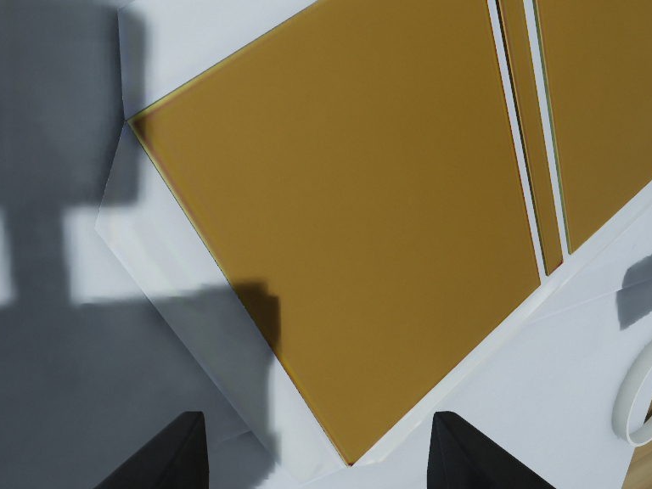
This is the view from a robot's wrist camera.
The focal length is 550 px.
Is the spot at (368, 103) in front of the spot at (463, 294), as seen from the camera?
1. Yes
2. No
1.
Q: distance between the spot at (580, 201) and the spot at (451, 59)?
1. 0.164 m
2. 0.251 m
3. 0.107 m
3.
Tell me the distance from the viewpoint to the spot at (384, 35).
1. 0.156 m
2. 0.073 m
1.
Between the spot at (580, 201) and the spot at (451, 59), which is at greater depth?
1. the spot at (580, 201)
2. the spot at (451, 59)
1.
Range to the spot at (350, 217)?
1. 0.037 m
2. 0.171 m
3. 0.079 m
2.
